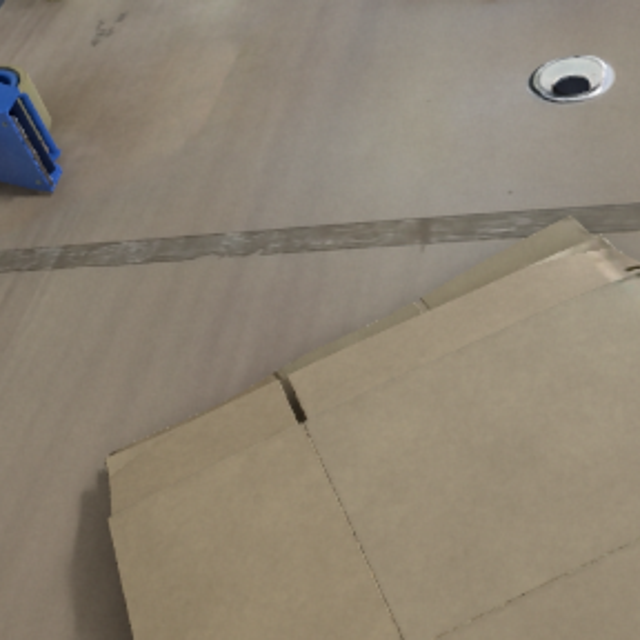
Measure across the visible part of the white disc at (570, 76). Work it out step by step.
Physical span ~ 5.0 cm
Edges: (531, 76), (601, 76)
Span in the image = 601 - 531 = 70 px
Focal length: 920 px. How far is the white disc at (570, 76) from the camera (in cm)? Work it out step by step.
Depth = focal length * physical span / span in the image = 920 * 5.0 / 70 = 65.7 cm
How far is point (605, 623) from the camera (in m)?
0.36
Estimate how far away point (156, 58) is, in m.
0.83
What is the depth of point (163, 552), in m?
0.43
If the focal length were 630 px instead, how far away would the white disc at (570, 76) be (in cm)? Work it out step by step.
Depth = focal length * physical span / span in the image = 630 * 5.0 / 70 = 45.0 cm
